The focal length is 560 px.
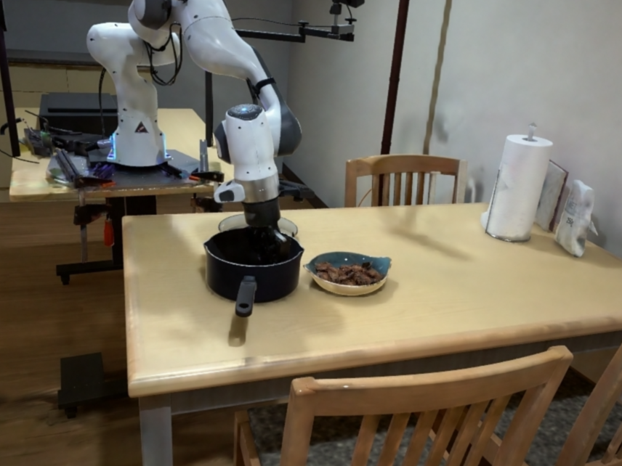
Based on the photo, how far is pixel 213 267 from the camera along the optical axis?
3.770 ft

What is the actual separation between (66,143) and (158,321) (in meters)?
1.03

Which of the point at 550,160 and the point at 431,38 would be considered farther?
the point at 431,38

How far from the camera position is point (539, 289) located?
131.9 cm

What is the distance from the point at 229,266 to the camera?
3.677 ft

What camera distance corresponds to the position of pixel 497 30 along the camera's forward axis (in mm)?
2029

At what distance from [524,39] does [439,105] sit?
55.5cm

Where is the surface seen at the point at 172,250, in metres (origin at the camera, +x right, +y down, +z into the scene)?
(-0.337, 0.044, 1.367)

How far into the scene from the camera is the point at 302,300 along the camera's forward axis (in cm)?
118.4

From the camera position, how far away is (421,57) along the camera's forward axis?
2533mm

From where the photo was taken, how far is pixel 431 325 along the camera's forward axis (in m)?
1.13

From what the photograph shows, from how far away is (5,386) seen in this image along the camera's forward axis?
2015mm

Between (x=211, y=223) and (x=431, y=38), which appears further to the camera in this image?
(x=431, y=38)

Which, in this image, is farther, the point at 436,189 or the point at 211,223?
the point at 436,189

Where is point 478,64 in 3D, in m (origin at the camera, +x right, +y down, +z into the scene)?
(0.643, -0.647, 2.144)

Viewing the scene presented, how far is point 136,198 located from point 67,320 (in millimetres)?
1004

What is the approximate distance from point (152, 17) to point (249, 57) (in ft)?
0.82
